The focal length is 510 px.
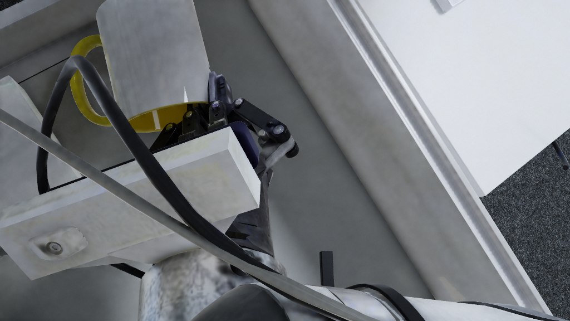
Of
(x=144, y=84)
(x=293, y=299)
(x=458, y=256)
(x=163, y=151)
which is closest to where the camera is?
(x=293, y=299)

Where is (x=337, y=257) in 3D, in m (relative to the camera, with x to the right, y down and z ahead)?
(0.052, 0.097, 0.509)

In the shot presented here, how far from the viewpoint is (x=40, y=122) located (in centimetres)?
41.4

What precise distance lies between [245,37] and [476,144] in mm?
254

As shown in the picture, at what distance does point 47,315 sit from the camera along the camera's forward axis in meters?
0.44

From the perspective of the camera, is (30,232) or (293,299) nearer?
(293,299)

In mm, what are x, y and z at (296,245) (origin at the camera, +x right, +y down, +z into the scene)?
(11, 84, 501)

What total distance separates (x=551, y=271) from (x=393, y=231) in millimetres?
1070

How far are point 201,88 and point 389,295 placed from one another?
0.821ft

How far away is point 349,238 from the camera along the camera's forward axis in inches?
20.25

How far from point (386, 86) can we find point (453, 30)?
0.17m

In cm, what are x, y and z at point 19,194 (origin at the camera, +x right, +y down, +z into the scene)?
(-21.0, 2.7, 40.2)

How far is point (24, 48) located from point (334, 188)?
0.32 m

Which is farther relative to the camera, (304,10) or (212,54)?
(212,54)

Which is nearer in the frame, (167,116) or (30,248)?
(30,248)

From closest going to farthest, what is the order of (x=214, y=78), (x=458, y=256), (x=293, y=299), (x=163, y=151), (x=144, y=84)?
(x=293, y=299) → (x=163, y=151) → (x=144, y=84) → (x=214, y=78) → (x=458, y=256)

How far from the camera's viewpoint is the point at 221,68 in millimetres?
503

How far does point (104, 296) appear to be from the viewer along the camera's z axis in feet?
1.49

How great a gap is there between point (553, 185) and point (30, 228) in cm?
144.6

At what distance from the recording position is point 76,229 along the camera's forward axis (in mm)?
249

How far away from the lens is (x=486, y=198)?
1353mm

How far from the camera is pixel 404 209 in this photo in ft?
1.54

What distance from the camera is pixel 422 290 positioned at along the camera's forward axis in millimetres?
527
